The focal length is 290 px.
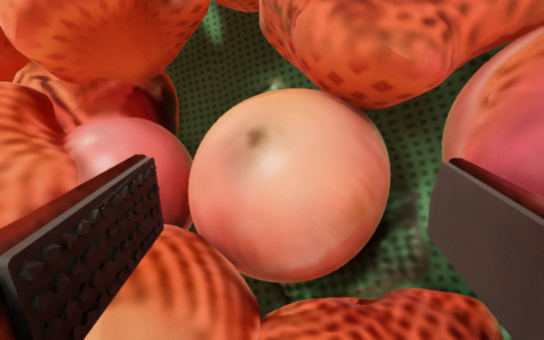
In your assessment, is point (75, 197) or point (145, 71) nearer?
point (75, 197)

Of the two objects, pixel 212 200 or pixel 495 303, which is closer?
pixel 495 303

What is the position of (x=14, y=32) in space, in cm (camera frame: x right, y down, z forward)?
(-9.0, -4.8, 10.3)

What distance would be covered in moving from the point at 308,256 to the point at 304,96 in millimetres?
57

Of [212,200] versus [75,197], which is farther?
[212,200]

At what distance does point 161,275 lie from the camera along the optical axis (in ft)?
0.280

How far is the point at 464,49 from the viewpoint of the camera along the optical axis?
0.090m

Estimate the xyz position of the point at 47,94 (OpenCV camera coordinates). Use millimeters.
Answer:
(-103, -34, 135)

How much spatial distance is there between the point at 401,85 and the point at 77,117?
0.141 m

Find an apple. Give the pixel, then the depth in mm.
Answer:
(308, 147), 94 mm

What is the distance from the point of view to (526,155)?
0.069 meters

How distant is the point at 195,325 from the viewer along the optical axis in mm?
80

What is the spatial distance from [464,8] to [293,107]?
0.190ft

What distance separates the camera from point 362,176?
3.86 inches

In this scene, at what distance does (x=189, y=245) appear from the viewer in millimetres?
104

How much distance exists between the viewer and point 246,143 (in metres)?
0.098

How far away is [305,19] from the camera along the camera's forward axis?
9.9 cm

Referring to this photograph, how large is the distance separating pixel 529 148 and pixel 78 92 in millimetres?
167
